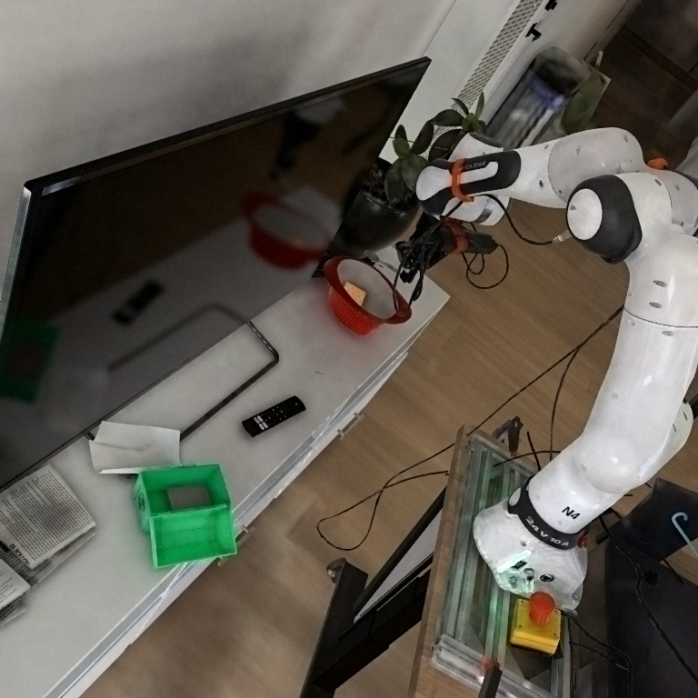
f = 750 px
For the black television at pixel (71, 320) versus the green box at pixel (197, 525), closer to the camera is the black television.
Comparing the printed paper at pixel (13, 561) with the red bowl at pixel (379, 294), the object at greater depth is the red bowl.
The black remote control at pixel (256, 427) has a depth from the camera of 4.6 ft.
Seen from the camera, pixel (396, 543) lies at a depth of 7.3 ft.
